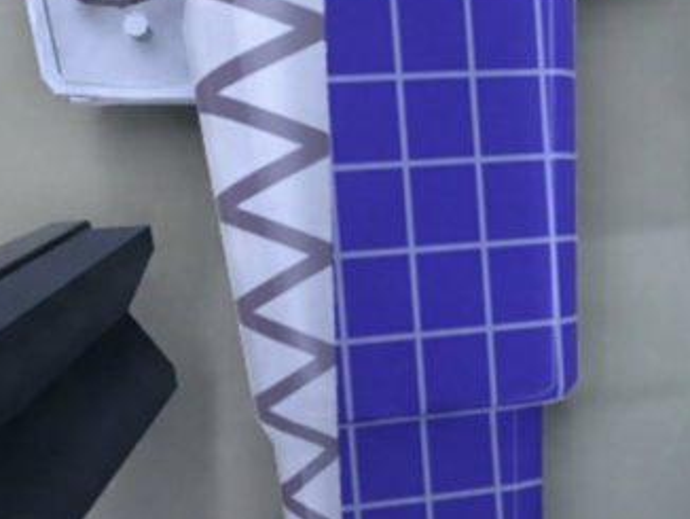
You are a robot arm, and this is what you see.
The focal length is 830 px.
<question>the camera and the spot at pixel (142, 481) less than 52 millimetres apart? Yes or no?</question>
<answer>no</answer>
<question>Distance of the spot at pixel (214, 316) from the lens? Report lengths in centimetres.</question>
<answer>About 13.2 centimetres from the camera.</answer>
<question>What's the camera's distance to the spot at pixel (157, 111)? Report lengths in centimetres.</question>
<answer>It's roughly 13.8 centimetres from the lens.</answer>
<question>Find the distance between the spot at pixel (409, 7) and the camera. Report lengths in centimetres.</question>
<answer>10.5 centimetres or so.</answer>
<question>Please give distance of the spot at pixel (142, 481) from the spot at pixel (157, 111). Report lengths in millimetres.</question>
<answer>Looks like 58 millimetres.</answer>
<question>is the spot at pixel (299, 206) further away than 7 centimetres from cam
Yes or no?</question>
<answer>yes</answer>
